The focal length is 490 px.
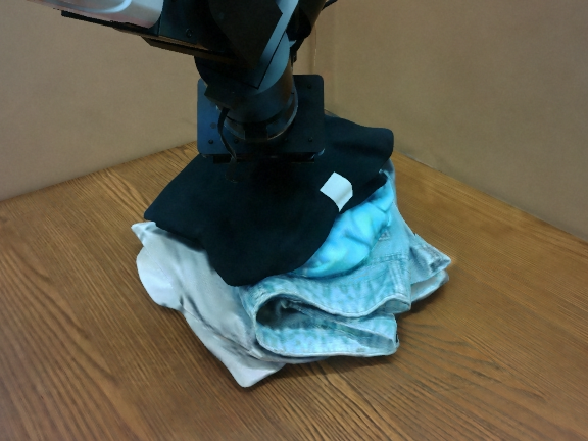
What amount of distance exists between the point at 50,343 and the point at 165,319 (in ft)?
0.38

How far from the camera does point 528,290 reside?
547 mm

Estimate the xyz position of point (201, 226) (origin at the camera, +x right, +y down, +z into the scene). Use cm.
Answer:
(-8.7, 0.5, 47.0)

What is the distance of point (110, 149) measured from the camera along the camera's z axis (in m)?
0.78

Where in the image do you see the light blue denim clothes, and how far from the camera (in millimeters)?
(338, 301), 461 millimeters

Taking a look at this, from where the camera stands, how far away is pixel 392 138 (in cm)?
53.4

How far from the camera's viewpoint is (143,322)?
1.730 feet

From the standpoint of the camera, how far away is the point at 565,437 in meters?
0.41

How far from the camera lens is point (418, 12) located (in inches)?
26.84

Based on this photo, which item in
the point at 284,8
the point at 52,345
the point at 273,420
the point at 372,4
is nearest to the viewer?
the point at 284,8

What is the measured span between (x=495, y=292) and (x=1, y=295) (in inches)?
21.84

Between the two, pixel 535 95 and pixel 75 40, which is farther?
pixel 75 40

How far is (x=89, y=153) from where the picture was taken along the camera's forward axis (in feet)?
2.49

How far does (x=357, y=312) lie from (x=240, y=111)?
0.23 metres

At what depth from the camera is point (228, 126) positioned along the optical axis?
366 mm

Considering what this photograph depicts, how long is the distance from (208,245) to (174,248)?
106 mm

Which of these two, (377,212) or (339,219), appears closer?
(339,219)

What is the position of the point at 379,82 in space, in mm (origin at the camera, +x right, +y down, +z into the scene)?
(136, -220, 783)
